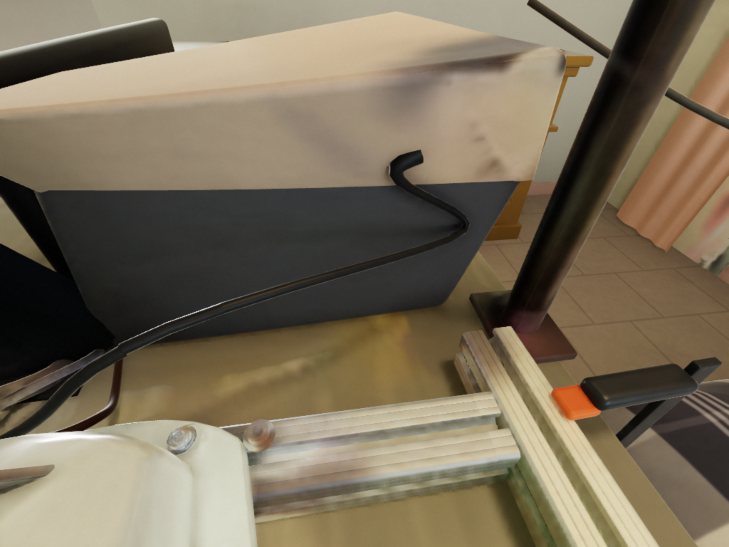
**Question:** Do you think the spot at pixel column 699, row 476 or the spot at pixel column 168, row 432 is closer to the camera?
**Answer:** The spot at pixel column 168, row 432 is closer to the camera.

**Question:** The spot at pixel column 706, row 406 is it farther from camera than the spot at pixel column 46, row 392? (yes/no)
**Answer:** yes

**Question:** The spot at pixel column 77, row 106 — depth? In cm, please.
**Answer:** Approximately 14.1cm.

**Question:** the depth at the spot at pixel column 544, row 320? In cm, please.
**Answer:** Close to 28.6cm.

